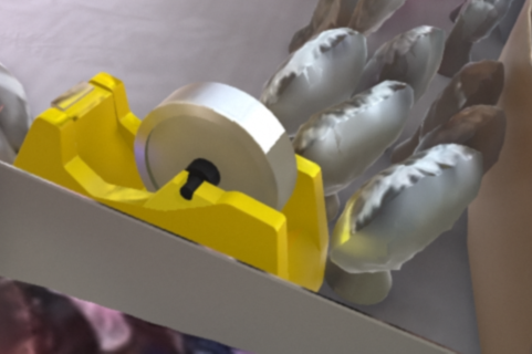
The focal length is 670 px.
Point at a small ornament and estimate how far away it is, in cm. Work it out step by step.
Pixel: (399, 211)
Endpoints: (365, 181), (429, 243)
Size in the image = √((429 − 365)² + (243 − 181)²) = 89 px
Physical size ≈ 4.4 cm
Distance = focal length × physical size / size in the image = 670 × 4.4 / 89 = 33.1 cm
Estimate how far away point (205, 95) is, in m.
0.33
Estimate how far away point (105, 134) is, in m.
0.39
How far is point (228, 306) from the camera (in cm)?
29.9
